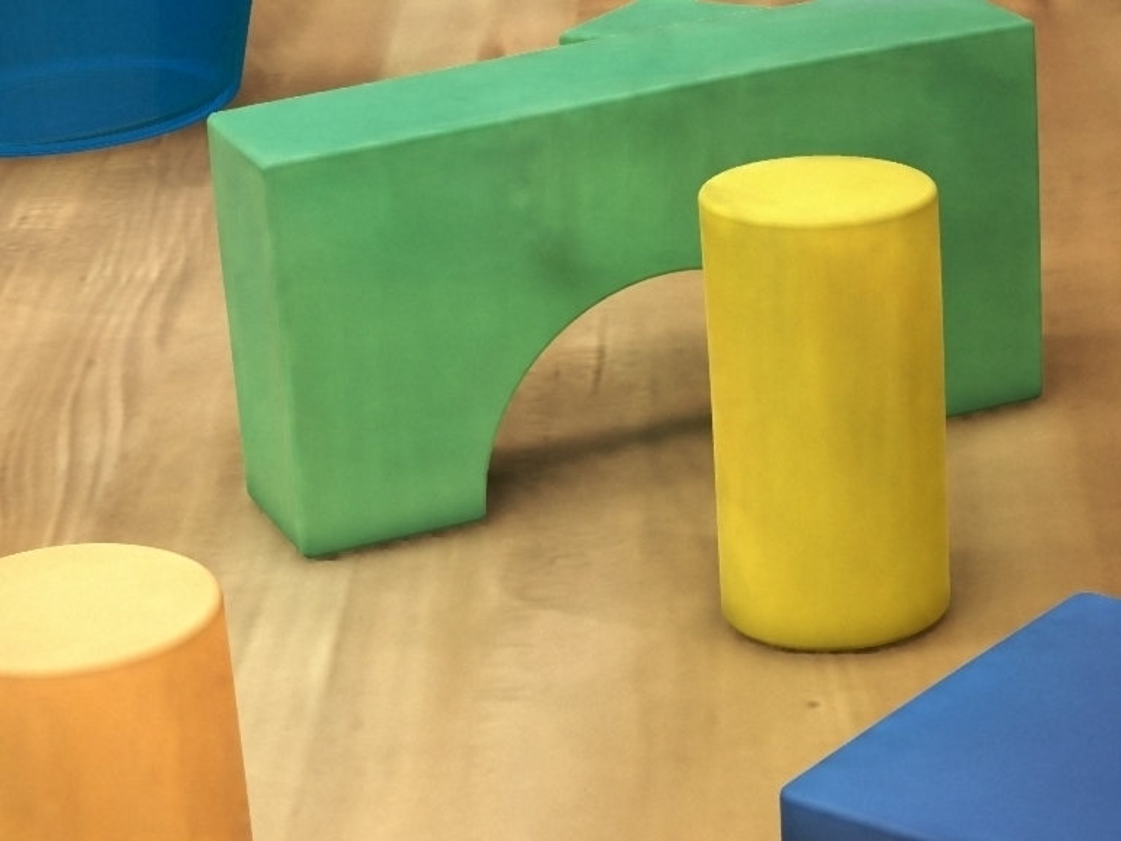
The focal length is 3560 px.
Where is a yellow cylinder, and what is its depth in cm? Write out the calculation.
Pixel: (819, 543)
Opposite edges: (815, 156), (843, 649)
Size in the image = √((843 - 815)² + (649 - 156)²) = 494 px
True size ≈ 8.2 cm
Depth = focal length · true size / size in the image = 3560 · 8.2 / 494 = 59.1 cm
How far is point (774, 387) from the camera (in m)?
0.575
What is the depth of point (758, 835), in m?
0.531
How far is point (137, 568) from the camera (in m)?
0.450
